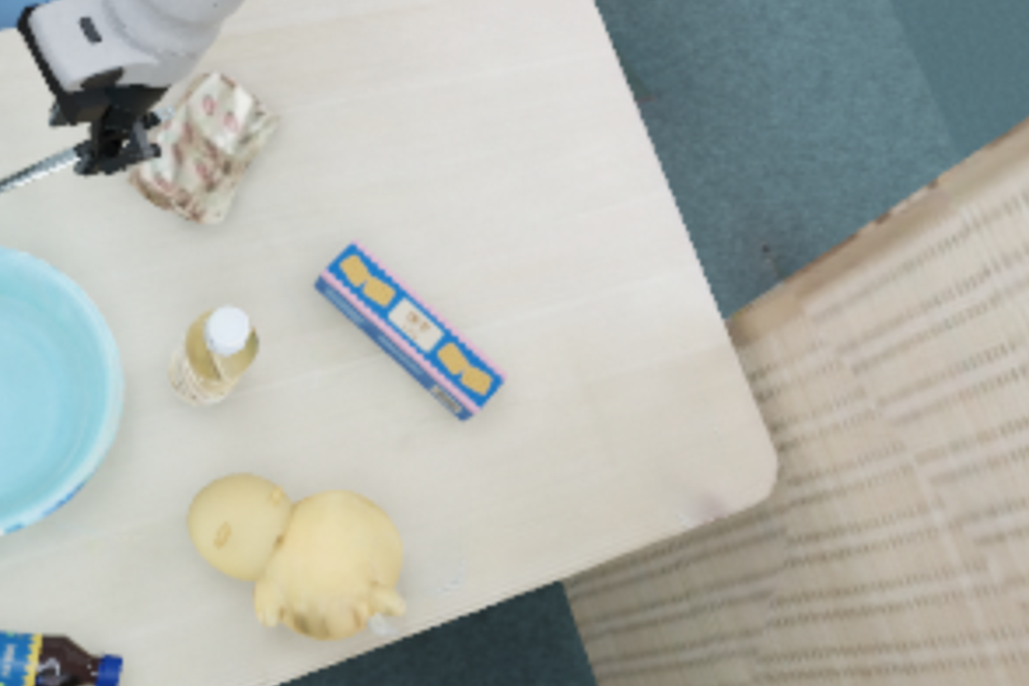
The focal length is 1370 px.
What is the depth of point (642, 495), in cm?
145.0
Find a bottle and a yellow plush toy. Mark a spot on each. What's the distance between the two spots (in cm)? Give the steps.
Bottle: at (218, 376), depth ≈ 123.0 cm
Yellow plush toy: at (313, 551), depth ≈ 121.8 cm
Difference across the image ≈ 17.6 cm
Depth difference = 123.0 - 121.8 = 1.2 cm
Distance = √(difference across the image² + depth difference²) = √(17.6² + 1.2²) = 17.6 cm
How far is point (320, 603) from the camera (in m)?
1.212
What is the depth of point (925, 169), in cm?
268.2
